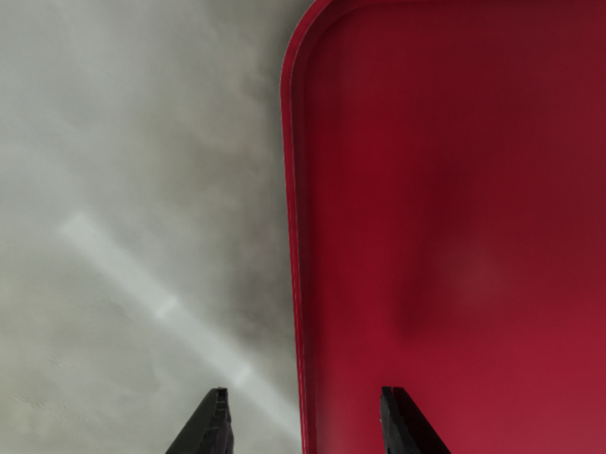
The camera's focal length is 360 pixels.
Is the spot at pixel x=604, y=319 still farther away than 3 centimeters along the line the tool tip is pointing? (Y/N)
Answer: N.
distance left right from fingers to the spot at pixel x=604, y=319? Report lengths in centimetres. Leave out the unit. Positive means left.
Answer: -8.2
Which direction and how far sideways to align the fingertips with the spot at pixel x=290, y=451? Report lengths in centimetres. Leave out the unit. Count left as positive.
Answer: 0.5
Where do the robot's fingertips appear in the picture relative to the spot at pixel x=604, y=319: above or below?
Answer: Below.
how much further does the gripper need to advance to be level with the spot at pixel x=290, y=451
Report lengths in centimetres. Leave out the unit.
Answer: 1.2
